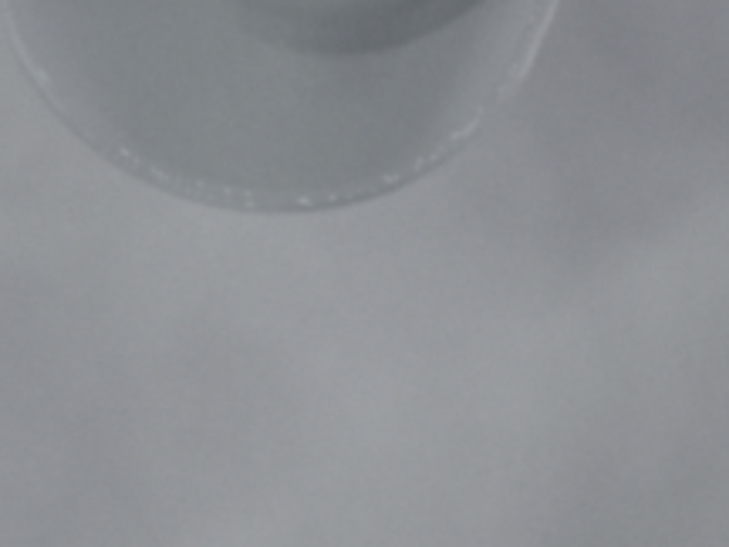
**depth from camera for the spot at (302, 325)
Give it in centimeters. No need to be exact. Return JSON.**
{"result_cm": 39}

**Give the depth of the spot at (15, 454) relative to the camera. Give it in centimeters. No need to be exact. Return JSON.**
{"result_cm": 38}

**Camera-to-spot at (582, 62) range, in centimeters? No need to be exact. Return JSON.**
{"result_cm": 40}

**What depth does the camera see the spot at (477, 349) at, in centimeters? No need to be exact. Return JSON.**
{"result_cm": 39}

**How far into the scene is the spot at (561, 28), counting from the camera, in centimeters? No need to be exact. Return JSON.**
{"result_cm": 40}

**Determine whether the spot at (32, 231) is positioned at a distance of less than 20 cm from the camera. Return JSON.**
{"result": false}

